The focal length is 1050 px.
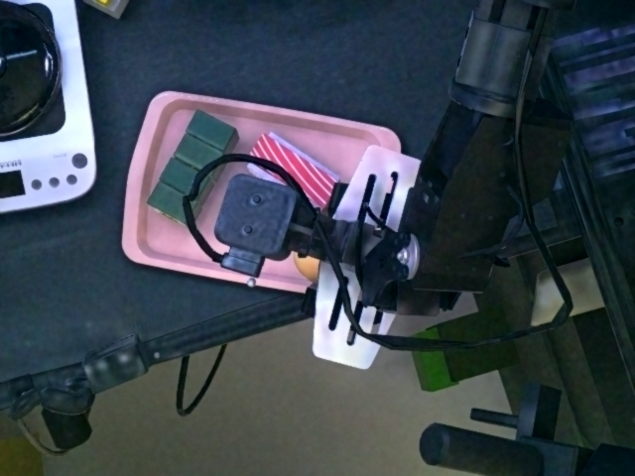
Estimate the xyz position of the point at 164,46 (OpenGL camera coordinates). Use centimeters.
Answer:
(-13.3, 16.6, -91.1)

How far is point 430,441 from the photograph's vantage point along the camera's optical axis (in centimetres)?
58.2

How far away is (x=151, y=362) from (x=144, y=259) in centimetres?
8.6

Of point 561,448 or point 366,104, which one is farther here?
point 366,104

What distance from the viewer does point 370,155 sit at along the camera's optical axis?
2.357ft

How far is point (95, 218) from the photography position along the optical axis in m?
0.892

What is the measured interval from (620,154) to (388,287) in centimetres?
34.7

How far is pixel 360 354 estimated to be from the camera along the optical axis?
0.715 metres

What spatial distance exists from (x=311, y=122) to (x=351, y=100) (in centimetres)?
4.2

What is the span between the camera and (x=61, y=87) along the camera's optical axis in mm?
872

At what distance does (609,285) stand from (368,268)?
29.9 centimetres

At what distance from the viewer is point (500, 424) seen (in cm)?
67.0

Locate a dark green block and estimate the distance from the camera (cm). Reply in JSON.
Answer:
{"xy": [207, 127], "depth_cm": 86.0}

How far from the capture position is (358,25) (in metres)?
0.912

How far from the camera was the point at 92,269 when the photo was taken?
887 millimetres

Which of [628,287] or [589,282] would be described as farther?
[589,282]

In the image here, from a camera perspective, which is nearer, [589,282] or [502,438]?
[502,438]

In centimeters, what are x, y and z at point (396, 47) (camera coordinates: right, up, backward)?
(6.8, 16.5, -90.9)
